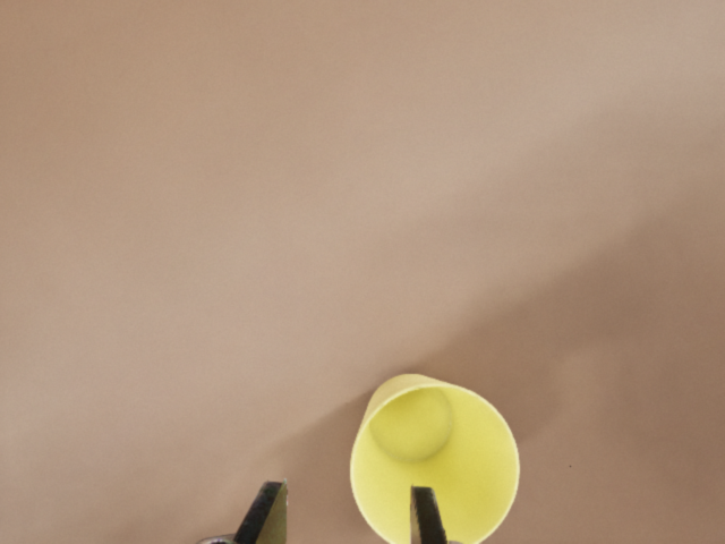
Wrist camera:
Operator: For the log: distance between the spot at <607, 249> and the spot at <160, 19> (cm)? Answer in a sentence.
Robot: The 3D distance between the spot at <607, 249> and the spot at <160, 19> comes to 32.7cm.
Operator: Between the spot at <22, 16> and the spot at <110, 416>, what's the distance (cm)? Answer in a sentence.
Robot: The distance of the spot at <22, 16> from the spot at <110, 416> is about 26.1cm.
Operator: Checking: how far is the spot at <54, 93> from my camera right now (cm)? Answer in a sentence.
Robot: From the viewpoint of this photo, the spot at <54, 93> is 29.1cm away.
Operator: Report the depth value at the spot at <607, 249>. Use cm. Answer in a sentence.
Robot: The camera sees the spot at <607, 249> at a depth of 29.8cm.
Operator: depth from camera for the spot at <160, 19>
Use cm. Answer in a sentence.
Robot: Measured from the camera, the spot at <160, 19> is 29.5cm away.
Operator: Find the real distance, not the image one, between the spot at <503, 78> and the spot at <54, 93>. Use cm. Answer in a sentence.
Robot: Measured point to point, the spot at <503, 78> and the spot at <54, 93> are 29.0cm apart.
